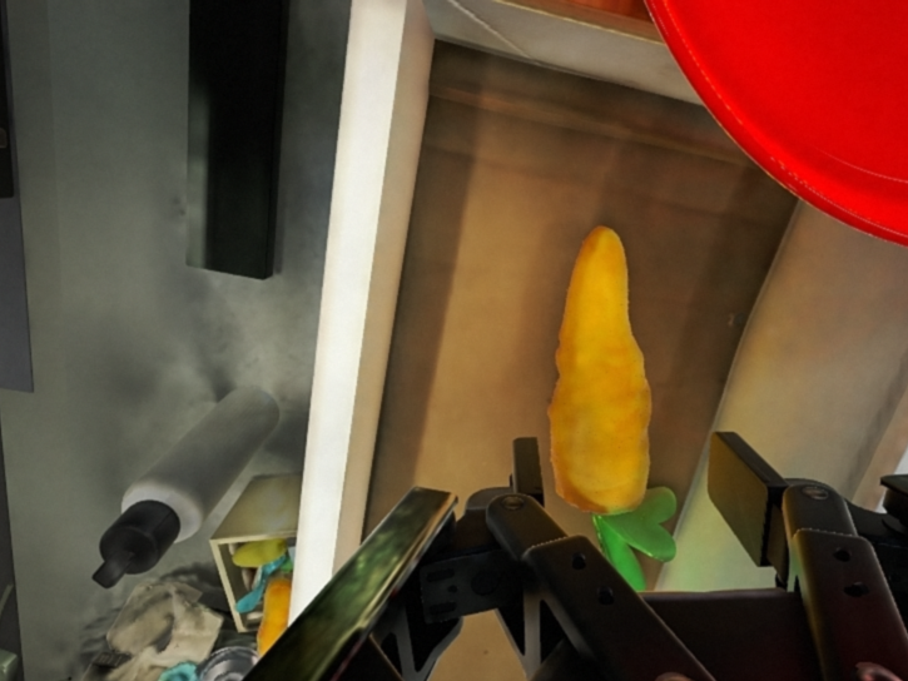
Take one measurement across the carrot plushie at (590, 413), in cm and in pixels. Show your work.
Physical size ≈ 3.9 cm
Opposite edges: (551, 422), (650, 402)
Size in the image = sqrt((650 - 551)^2 + (422 - 402)^2) = 101 px
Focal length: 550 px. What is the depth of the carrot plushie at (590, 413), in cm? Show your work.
Distance = focal length * physical size / size in the image = 550 * 3.9 / 101 = 21.2 cm
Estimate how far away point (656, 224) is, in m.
0.217
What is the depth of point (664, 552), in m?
0.235
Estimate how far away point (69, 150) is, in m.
0.609
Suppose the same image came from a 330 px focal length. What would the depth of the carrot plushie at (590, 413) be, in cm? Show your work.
Distance = focal length * physical size / size in the image = 330 * 3.9 / 101 = 12.7 cm
